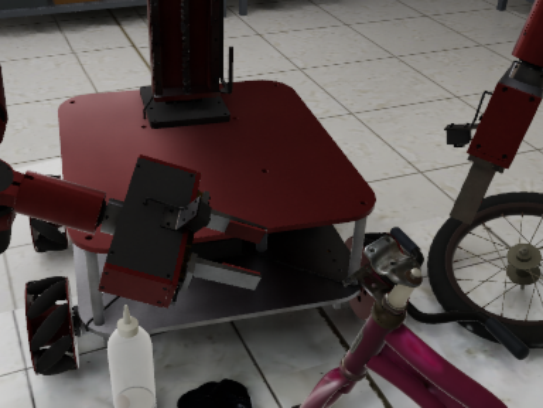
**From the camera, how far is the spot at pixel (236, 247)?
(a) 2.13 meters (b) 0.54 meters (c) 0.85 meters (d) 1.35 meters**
d

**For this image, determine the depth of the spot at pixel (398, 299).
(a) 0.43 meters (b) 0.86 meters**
b

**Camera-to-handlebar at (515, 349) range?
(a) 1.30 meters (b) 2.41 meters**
a

